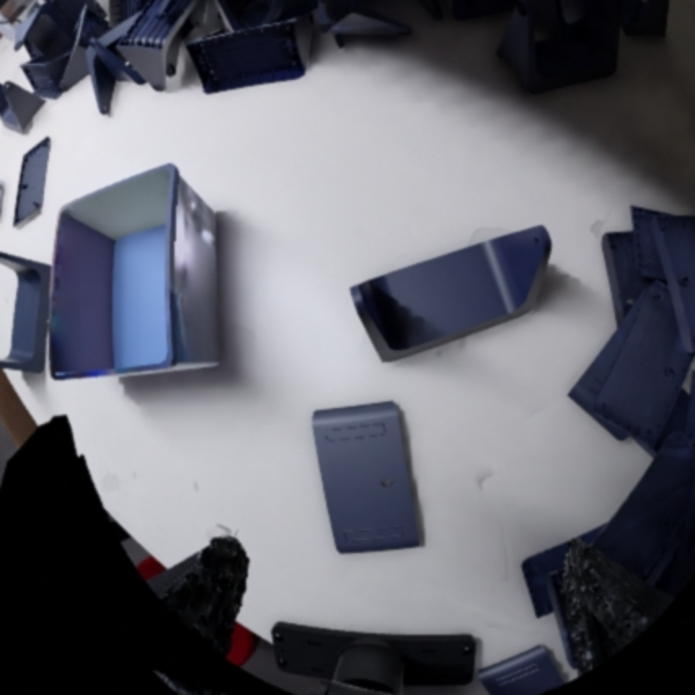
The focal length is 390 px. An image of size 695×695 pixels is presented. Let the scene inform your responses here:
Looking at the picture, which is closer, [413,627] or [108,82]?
[413,627]

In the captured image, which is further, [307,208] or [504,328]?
[307,208]

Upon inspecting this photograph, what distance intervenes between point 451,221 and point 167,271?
0.813 feet

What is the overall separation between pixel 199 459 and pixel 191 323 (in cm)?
13.9

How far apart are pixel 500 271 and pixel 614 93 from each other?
0.28 meters

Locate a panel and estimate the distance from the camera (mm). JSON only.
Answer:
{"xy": [346, 446], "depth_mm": 330}

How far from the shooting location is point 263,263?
36.5 centimetres

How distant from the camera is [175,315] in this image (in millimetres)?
285

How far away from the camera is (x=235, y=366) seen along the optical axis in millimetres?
364

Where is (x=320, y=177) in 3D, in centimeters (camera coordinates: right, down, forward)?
(-3.0, -16.5, 36.1)

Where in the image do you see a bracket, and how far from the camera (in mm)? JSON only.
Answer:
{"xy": [565, 64], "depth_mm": 306}

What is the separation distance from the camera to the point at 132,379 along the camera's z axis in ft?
1.27

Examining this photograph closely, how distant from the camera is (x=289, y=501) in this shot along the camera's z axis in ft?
1.14

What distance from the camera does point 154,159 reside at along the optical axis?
404mm

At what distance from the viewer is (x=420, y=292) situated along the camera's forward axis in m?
0.32

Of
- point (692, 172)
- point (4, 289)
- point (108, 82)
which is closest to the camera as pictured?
point (692, 172)

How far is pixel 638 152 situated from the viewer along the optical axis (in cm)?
30.1

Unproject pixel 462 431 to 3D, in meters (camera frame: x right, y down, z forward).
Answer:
(0.096, 0.074, 0.323)

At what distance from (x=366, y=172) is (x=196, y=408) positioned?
0.927 feet

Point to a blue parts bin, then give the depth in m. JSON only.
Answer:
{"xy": [149, 239], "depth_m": 0.391}
